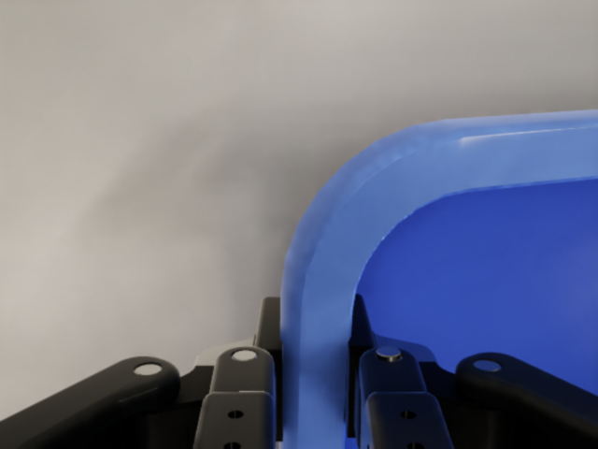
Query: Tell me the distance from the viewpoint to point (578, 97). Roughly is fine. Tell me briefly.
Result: The camera is 23 cm from point (578, 97).
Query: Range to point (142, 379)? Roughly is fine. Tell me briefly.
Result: Roughly 12 cm from the viewpoint.
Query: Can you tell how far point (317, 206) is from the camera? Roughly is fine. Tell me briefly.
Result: Maybe 13 cm.
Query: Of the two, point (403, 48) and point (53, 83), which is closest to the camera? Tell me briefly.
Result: Point (53, 83) is the nearer one.
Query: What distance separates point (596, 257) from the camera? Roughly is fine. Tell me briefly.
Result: Close to 22 cm.
